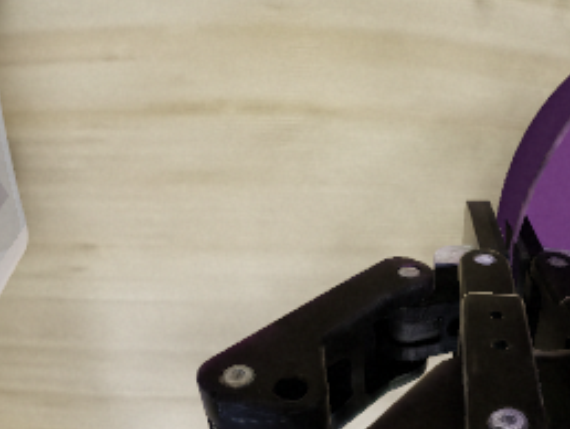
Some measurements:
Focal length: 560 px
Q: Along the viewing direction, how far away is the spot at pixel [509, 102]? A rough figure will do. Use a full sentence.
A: From where the picture was taken, the spot at pixel [509, 102] is about 0.20 m away.
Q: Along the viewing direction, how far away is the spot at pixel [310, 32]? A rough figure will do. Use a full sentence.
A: From where the picture was taken, the spot at pixel [310, 32] is about 0.19 m away.
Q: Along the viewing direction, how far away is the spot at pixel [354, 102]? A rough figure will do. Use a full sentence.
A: From where the picture was taken, the spot at pixel [354, 102] is about 0.20 m away.
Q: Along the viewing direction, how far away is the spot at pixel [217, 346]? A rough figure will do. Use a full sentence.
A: From where the picture was taken, the spot at pixel [217, 346] is about 0.24 m away.
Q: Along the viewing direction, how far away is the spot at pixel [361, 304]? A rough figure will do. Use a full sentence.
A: From where the picture was taken, the spot at pixel [361, 304] is about 0.11 m away.
